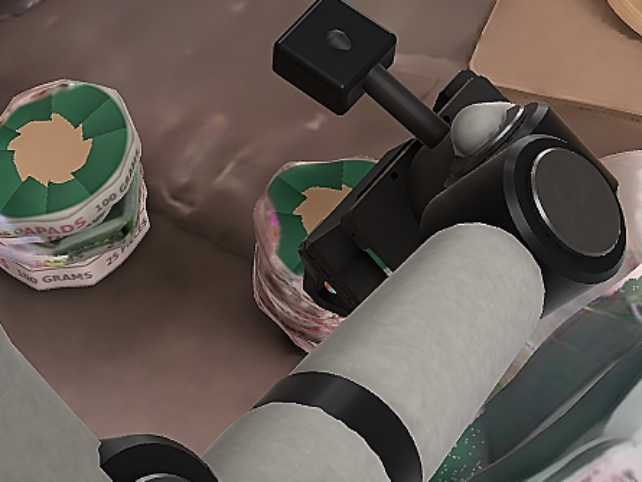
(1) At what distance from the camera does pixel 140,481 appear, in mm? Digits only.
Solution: 683
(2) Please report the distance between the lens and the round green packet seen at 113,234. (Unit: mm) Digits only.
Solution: 1251
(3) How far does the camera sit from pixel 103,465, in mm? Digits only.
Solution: 677
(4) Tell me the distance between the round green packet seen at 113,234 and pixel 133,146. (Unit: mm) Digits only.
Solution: 48
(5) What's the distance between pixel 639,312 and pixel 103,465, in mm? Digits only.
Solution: 542
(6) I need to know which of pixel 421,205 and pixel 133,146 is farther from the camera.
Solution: pixel 133,146
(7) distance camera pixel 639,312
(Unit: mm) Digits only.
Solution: 1171
